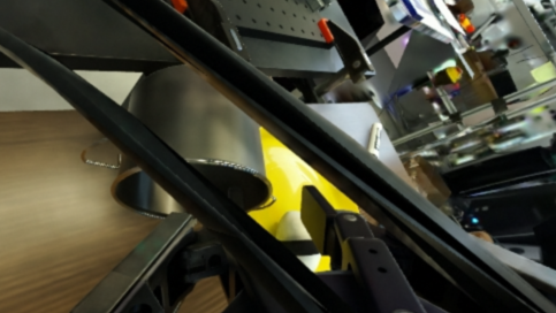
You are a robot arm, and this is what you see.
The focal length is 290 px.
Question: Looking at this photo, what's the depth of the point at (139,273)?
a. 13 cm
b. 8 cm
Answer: b.

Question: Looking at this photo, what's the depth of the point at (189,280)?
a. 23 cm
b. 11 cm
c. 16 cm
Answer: b.

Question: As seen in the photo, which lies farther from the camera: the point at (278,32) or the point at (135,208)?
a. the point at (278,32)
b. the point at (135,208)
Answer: a.

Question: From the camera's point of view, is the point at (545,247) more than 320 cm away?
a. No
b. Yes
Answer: a.

